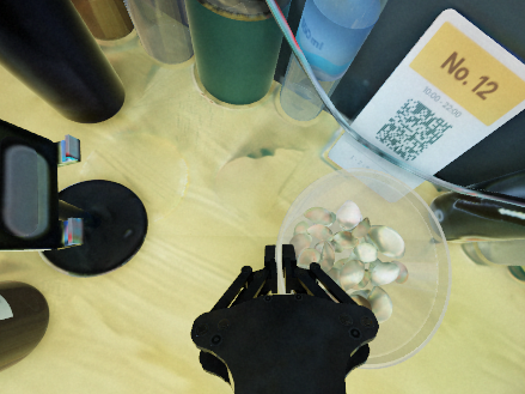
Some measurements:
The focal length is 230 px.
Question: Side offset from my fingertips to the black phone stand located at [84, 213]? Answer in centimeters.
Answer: Left 16.6 centimeters.

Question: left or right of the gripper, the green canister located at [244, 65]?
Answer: Left.

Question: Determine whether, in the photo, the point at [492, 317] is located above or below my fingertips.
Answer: Below.

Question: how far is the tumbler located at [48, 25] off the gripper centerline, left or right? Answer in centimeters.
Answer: Left 16.1 centimeters.

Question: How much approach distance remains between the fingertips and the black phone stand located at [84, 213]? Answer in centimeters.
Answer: 3.9 centimeters.

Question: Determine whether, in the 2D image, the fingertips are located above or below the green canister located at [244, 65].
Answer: Below.

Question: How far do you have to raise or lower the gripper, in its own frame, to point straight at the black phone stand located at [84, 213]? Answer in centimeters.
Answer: Up 1.0 centimeters.

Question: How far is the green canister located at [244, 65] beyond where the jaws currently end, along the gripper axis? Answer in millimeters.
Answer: 140 millimeters.

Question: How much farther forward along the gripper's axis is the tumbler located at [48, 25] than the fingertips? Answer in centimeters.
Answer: 7.8 centimeters.

